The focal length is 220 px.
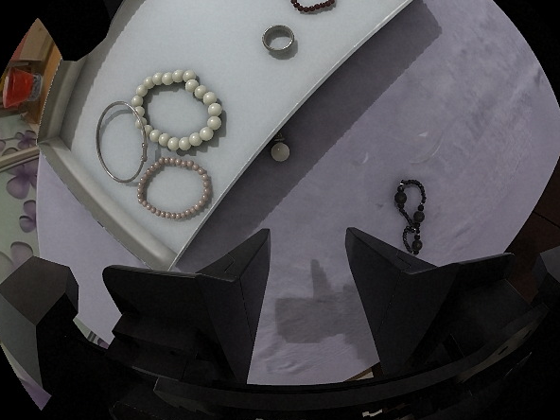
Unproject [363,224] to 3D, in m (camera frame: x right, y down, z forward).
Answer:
(0.071, 0.012, 0.177)

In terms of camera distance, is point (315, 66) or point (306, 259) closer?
point (315, 66)

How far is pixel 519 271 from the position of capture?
1.792ft

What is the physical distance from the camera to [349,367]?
266 millimetres

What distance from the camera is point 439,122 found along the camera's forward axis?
0.139 m

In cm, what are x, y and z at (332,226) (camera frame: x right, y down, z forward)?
(4.4, 1.4, 17.9)

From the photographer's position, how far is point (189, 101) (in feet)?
0.470

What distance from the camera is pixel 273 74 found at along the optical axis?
0.135 m

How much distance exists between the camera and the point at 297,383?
11.42 inches

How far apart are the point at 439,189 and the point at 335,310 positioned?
16.3cm

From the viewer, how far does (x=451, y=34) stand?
0.106 m

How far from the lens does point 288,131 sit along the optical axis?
0.152 m

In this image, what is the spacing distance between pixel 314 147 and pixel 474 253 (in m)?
0.229

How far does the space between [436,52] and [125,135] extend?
27.8cm

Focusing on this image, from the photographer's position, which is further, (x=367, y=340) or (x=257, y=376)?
(x=257, y=376)

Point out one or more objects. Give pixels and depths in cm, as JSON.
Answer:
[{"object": "small bead bracelet", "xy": [192, 166], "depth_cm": 15.8}, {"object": "white bead bracelet", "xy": [188, 78], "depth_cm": 13.0}, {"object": "thin metal bangle", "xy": [146, 147], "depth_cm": 14.5}, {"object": "pearl earring", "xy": [282, 152], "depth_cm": 14.6}, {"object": "ring", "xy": [264, 40], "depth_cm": 12.0}, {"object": "black bead bracelet", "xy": [417, 215], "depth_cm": 16.3}]

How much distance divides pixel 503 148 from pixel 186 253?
34.7 cm
